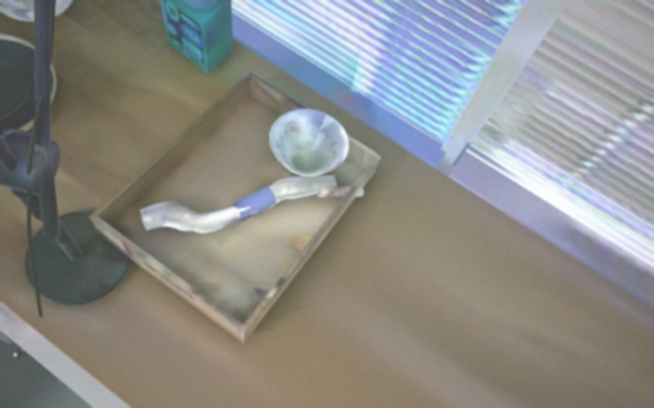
<question>If I'm looking through this camera, how far away is pixel (492, 237) in mm? Just the number.</question>
<answer>941</answer>
<question>Looking at this photo, what's the depth of pixel (86, 300) in mm? Just the number.</question>
<answer>776</answer>
<question>How far off is the patterned bowl at (322, 138) from whoever took this picture in mm? Just the number.</question>
<answer>932</answer>
<question>Guess how far pixel (41, 406) is from the lens. (Unit: mm) Just the number.</question>
<answer>1588</answer>
<question>nearer the camera? pixel (252, 241) or pixel (142, 87)</question>
<answer>pixel (252, 241)</answer>
<question>how far is pixel (41, 406) from pixel (298, 84) in real life
(Unit: mm) Just the number.</question>
<answer>1300</answer>
